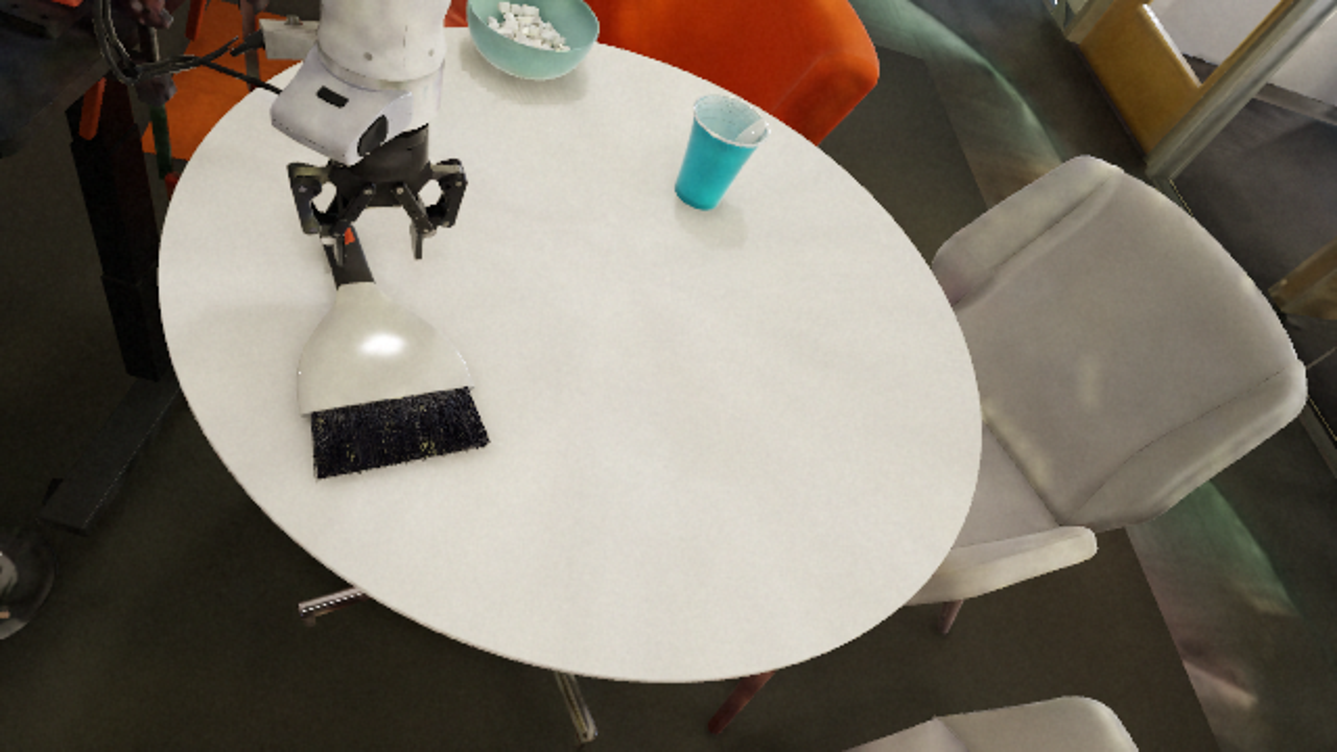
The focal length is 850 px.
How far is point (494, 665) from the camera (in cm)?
139.6
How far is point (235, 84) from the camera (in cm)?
199.7
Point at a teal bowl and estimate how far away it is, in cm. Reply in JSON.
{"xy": [581, 40], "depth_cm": 116.0}
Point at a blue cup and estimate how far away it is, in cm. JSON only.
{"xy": [717, 170], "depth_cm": 102.0}
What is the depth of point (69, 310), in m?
1.52
